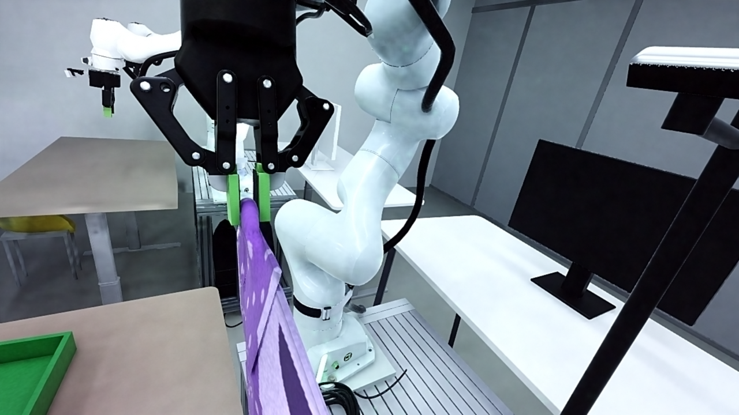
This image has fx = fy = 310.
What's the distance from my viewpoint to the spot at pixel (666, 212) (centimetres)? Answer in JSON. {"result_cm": 77.2}
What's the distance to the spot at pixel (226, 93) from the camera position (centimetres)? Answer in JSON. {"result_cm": 20.5}
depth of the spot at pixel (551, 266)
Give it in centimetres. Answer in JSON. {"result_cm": 118.7}
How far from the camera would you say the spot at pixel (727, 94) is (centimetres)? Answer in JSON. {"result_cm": 19.4}
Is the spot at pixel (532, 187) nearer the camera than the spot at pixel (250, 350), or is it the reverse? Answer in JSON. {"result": "spot at pixel (250, 350)"}
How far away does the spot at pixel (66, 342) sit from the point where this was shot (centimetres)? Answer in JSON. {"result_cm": 51.9}
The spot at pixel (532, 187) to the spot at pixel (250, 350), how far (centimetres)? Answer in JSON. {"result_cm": 109.7}
